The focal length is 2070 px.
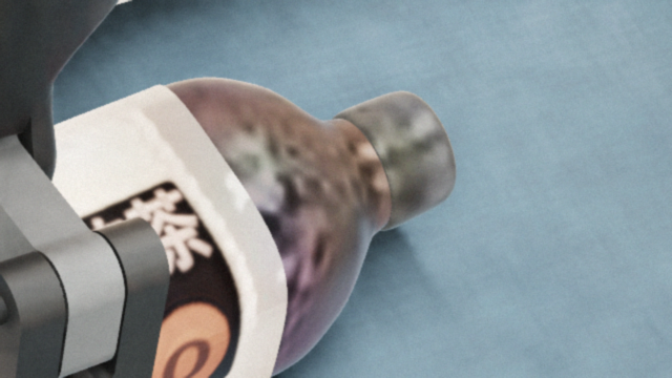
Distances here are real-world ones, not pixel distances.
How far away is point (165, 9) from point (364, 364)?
0.111 m

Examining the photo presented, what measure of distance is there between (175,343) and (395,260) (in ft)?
0.294

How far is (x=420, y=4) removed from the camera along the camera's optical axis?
0.528 meters

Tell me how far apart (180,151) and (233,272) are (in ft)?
0.094

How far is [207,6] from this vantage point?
51.8 centimetres

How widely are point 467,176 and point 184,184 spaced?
0.345ft

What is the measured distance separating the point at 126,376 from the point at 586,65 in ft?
0.808

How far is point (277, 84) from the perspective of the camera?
0.506 meters

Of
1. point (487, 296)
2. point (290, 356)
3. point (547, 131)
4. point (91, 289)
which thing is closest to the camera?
point (91, 289)

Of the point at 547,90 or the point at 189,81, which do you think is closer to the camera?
the point at 189,81

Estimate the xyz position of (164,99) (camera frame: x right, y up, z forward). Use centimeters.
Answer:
(-3.5, 1.8, 42.6)

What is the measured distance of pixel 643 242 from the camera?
1.618 feet

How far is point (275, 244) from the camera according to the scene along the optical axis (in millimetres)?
411

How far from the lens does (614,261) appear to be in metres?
0.489

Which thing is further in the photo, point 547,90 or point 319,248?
point 547,90

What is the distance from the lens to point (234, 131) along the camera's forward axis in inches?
16.65

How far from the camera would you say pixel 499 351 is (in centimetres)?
47.0

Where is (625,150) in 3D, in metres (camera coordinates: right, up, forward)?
(0.071, 0.009, 0.509)

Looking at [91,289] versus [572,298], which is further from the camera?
[572,298]

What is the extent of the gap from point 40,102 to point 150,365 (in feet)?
0.138

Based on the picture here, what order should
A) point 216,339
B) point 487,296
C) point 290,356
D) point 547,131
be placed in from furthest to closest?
point 547,131 → point 487,296 → point 290,356 → point 216,339

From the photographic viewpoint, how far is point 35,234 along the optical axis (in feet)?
0.954

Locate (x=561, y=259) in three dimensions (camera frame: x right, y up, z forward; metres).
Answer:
(0.053, -0.017, 0.487)
